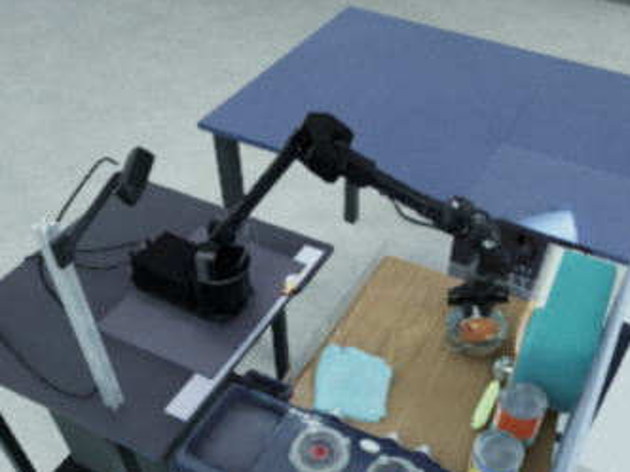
Question: Determine whether the blue cloth seen at 334,387 is positioned at a distance of less than 800 mm from the camera. Reply YES or NO.
Answer: NO

Question: Which of the point at 152,253 and the tomato sauce can seen at 517,408 is at the greater distance from the camera?
Answer: point at 152,253

Question: Please report the distance between the lens and the point at 334,209. I need it in millimetres. Number only.
Answer: 2505

Question: How much more depth does the point at 357,272 have than the point at 511,440, in millimetres? Number only.
Answer: 1341

Question: what depth is the point at 482,241 at
I need it in millimetres. Number only.
Answer: 988

Question: Tell me how far it is between the tomato sauce can seen at 517,408 and the point at 334,209. I need it in millimetres. Number only.
Answer: 1638

